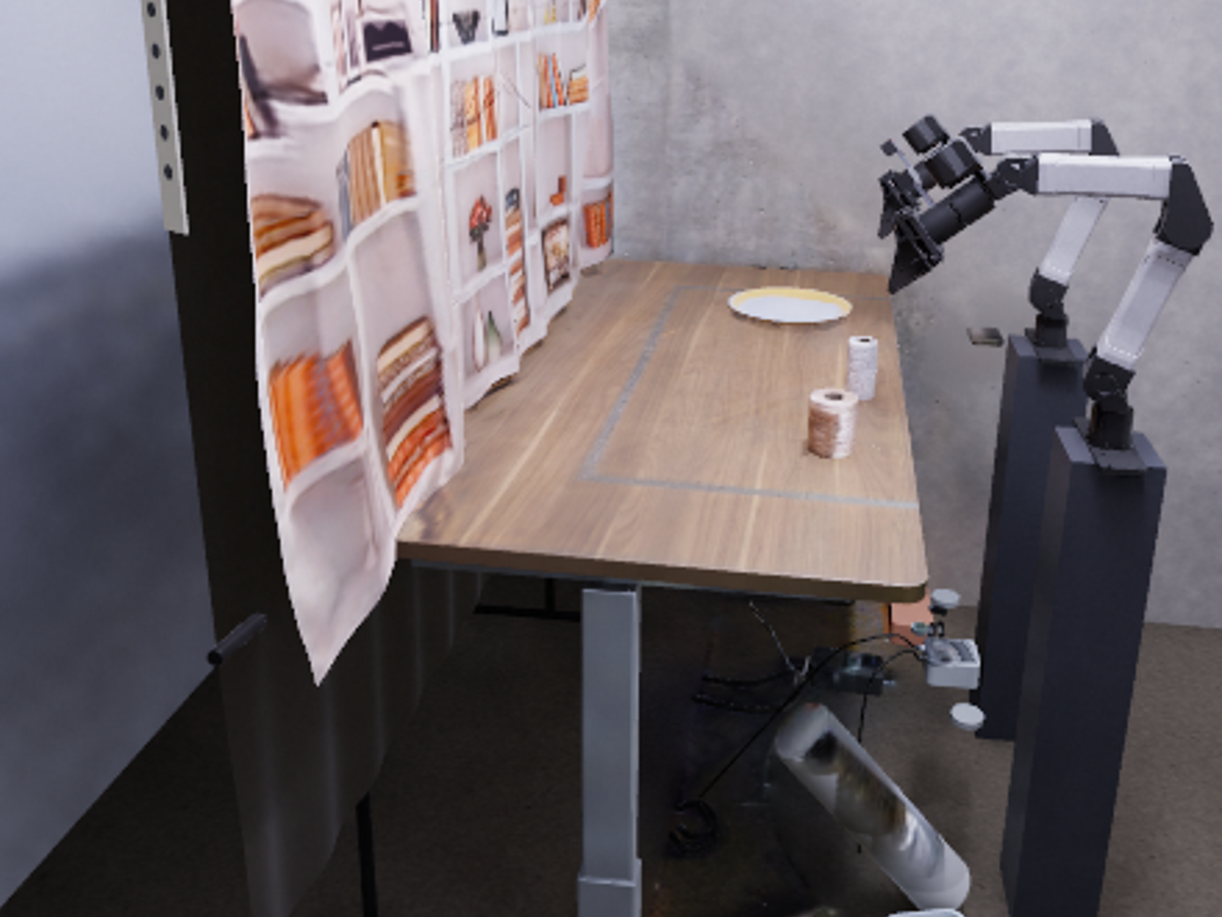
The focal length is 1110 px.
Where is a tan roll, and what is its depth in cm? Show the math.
Location: (837, 415)
Endpoints: (833, 389), (833, 458)
Apparent size = 458 - 389 = 69 px
True size ≈ 10.4 cm
Distance from the camera = focal length × true size / apparent size = 1110 × 10.4 / 69 = 167.3 cm
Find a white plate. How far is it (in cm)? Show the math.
Location: (834, 307)
Endpoints: (731, 307), (852, 307)
Apparent size = 852 - 731 = 121 px
True size ≈ 26.1 cm
Distance from the camera = focal length × true size / apparent size = 1110 × 26.1 / 121 = 239.4 cm
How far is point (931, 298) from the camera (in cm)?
270.9
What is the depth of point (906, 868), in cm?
182.1
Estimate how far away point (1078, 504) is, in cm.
168.4
